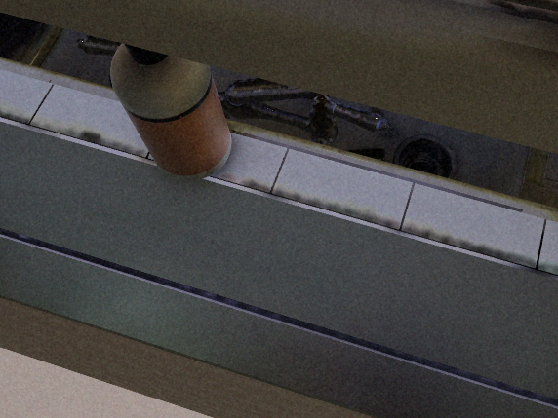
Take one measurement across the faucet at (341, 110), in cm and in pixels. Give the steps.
Real size ≈ 8.2 cm
Endpoints: (313, 101), (388, 127)
Size in the image = √((388 - 313)² + (127 - 101)²) = 79 px
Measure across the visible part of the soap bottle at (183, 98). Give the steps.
Real size ≈ 6.6 cm
Endpoints: (135, 127), (214, 81)
Size in the image = √((214 - 135)² + (127 - 81)²) = 91 px
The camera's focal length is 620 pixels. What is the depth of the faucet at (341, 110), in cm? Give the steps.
Depth = focal length · real size / size in the image = 620 · 8.2 / 79 = 64.4 cm
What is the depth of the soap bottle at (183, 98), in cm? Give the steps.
Depth = focal length · real size / size in the image = 620 · 6.6 / 91 = 45.0 cm
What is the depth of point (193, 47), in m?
0.292
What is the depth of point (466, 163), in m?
1.043
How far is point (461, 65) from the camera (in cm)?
24.8
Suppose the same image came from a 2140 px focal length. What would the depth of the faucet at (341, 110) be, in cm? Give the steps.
Depth = focal length · real size / size in the image = 2140 · 8.2 / 79 = 222.1 cm
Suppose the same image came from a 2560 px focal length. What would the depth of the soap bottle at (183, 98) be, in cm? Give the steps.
Depth = focal length · real size / size in the image = 2560 · 6.6 / 91 = 185.7 cm
